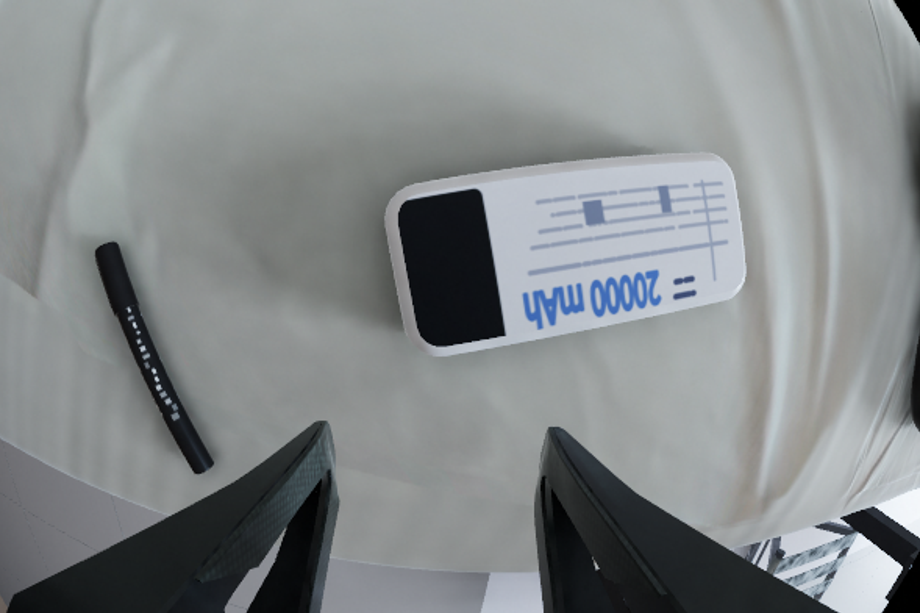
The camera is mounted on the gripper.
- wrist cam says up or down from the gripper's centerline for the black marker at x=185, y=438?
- down
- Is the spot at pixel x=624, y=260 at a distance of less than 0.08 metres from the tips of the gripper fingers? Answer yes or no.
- no
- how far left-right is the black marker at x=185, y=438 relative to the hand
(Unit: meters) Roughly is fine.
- left: 0.14 metres
